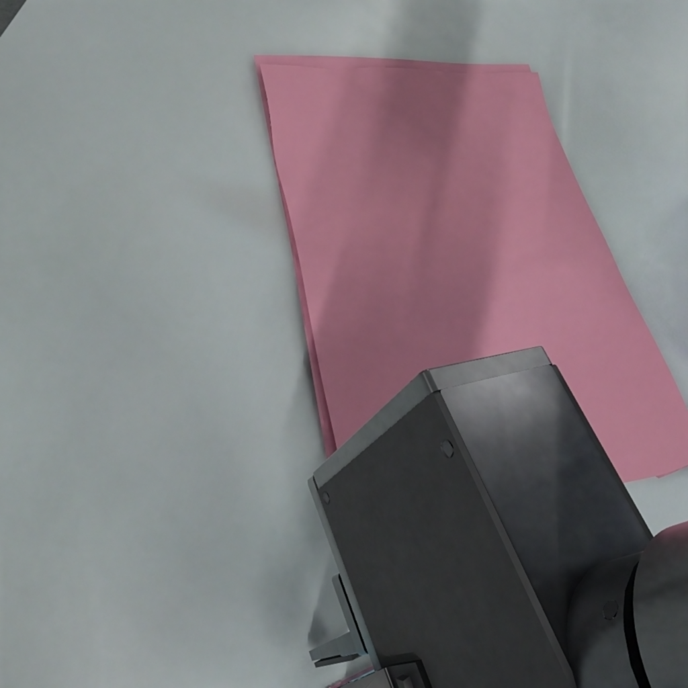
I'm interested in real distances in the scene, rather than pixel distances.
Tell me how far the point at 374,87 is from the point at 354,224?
116 millimetres

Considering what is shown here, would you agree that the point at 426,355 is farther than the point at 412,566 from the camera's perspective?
Yes

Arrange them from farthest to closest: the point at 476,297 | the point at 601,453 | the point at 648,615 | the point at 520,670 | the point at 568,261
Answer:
the point at 568,261 > the point at 476,297 > the point at 601,453 > the point at 520,670 > the point at 648,615

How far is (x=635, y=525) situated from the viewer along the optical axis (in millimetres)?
143

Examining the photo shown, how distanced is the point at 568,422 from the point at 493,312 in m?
0.216

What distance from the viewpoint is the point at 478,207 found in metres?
0.394

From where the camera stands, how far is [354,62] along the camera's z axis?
42.1 centimetres

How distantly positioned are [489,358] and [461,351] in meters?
0.195

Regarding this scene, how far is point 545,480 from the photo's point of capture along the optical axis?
13.9 cm

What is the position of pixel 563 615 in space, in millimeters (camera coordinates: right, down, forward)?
(46, 56, 123)

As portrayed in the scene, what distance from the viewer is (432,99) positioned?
16.64 inches

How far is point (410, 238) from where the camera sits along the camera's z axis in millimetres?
370

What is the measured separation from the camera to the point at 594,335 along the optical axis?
37.0 centimetres

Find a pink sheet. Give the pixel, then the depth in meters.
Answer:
[312, 346], 0.324 meters

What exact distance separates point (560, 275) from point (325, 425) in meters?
0.188

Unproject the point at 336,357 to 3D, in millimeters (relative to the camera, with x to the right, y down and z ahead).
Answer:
(-4, 7, 323)

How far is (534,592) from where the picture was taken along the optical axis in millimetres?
123

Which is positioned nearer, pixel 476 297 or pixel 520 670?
pixel 520 670
